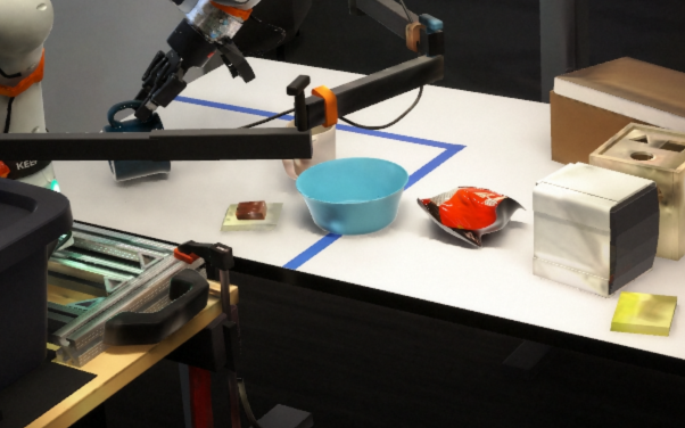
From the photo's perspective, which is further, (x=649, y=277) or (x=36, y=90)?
(x=649, y=277)

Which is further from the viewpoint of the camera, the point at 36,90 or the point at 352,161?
the point at 352,161

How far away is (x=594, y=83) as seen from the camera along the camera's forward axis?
8.930 feet

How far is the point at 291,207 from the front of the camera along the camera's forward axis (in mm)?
2701

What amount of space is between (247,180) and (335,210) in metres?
0.296

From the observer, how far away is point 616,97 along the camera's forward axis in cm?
266.3

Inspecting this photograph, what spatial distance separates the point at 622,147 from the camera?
2.496 metres

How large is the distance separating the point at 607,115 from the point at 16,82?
3.148 feet

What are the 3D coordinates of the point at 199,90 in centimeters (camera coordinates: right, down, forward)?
(-26.9, -23.3, 321.8)

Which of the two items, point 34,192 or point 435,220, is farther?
point 435,220

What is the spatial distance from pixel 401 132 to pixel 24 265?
1.072 metres

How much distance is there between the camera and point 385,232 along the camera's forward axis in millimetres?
2596

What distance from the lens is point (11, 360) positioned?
81.05 inches

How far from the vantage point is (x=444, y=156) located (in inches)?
112.41

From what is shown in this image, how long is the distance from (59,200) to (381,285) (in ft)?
1.842

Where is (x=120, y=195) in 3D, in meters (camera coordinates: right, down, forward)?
(-0.363, -0.031, 2.786)

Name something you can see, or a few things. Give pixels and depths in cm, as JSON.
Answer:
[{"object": "blue bowl", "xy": [355, 183], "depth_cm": 269.7}, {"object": "snack bag", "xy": [476, 207], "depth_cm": 250.4}, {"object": "container", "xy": [593, 228], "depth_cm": 233.0}]

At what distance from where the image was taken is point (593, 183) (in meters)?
2.369
